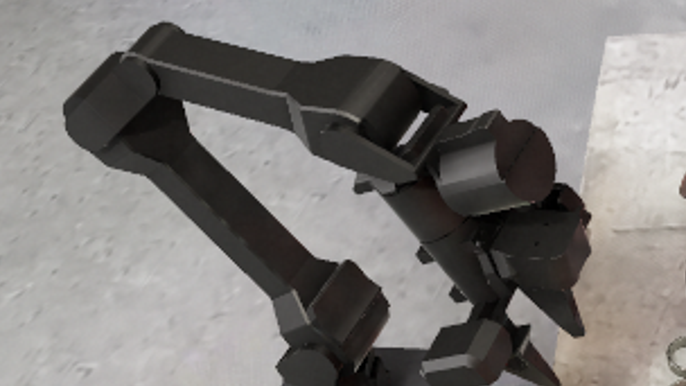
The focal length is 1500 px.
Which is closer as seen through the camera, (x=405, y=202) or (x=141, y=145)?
(x=405, y=202)

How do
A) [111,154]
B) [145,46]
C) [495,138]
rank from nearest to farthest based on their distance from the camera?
[495,138]
[145,46]
[111,154]

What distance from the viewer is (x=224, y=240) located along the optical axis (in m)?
1.219

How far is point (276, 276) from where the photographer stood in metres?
1.217

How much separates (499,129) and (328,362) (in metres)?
0.321

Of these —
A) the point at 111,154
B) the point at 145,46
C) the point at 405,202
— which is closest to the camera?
the point at 405,202

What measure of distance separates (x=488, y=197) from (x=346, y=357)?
27.7cm

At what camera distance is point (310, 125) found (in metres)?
1.034

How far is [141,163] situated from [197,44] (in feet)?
0.432

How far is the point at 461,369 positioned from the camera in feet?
3.392

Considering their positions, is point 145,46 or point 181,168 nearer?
point 145,46

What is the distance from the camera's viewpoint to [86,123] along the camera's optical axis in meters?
1.161

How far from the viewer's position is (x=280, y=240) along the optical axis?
1226mm

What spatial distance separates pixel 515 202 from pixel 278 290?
303mm

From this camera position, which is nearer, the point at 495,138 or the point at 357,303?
the point at 495,138

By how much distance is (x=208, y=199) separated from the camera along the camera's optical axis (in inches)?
47.25

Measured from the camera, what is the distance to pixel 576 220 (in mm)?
1042

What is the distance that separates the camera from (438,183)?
1.015 m

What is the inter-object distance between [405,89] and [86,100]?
0.260 meters

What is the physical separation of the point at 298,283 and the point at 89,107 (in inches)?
8.76

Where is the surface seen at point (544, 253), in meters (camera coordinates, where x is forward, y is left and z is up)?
(1.027, -0.138, -0.042)

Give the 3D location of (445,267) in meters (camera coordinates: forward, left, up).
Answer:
(1.074, -0.073, -0.053)

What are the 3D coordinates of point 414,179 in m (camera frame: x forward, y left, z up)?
(1.004, -0.047, 0.009)
